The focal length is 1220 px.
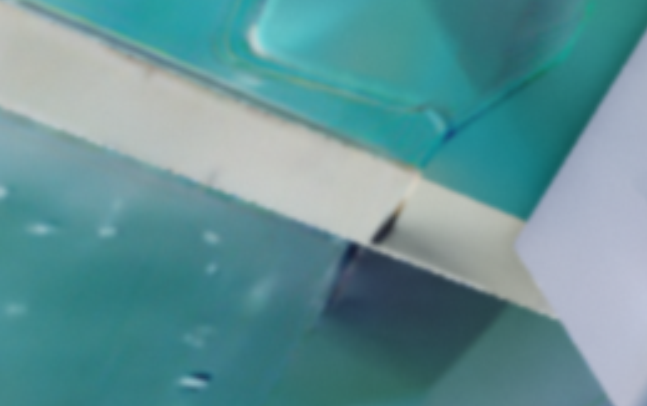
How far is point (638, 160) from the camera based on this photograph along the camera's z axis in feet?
1.545

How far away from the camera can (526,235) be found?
52.9 cm

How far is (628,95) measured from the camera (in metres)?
0.495

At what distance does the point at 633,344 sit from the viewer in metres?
0.431
